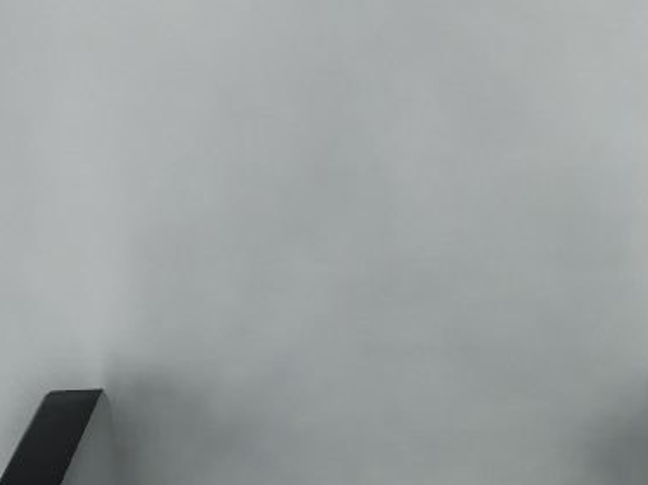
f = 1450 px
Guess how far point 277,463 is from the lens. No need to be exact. 17 centimeters
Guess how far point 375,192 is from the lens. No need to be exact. 16 centimeters
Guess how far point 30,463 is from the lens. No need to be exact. 14 centimeters
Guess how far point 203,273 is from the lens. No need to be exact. 16 centimeters
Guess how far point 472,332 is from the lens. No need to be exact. 16 centimeters
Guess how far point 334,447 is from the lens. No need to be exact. 17 centimeters
